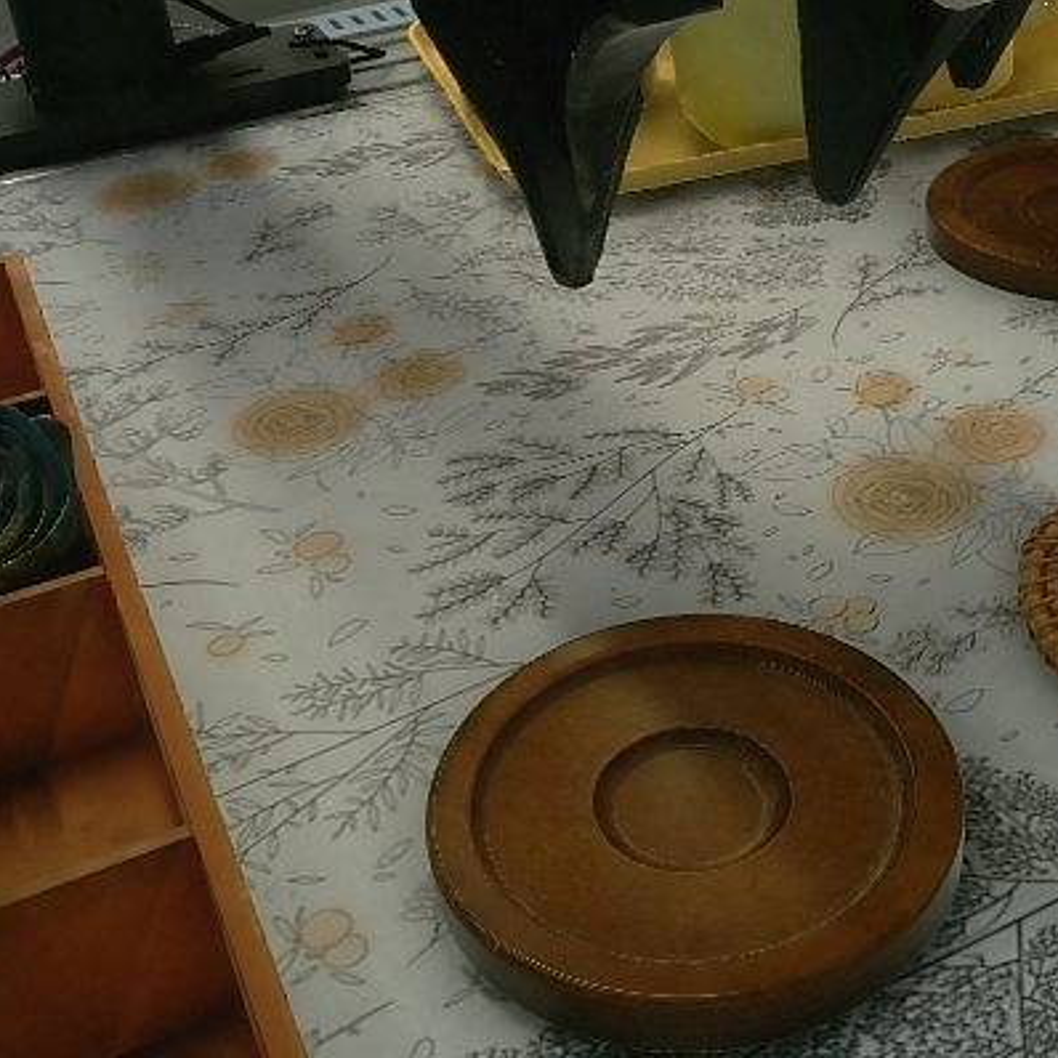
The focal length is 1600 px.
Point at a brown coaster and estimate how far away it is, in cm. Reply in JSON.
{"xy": [623, 793], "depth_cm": 33.6}
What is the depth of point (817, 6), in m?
0.40
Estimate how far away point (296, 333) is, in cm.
52.9
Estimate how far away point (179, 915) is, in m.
0.28
